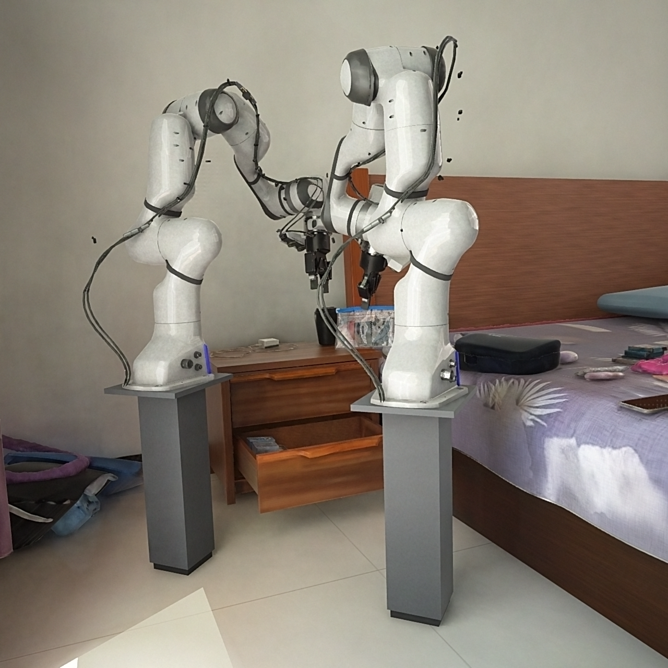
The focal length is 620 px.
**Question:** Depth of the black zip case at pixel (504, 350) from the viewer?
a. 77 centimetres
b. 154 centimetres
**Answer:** b

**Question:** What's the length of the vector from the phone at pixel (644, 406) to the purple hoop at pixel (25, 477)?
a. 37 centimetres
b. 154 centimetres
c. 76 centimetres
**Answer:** b

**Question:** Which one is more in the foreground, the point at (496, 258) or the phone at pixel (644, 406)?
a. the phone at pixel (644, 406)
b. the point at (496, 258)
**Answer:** a

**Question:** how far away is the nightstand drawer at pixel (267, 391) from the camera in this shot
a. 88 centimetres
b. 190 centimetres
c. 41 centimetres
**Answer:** b

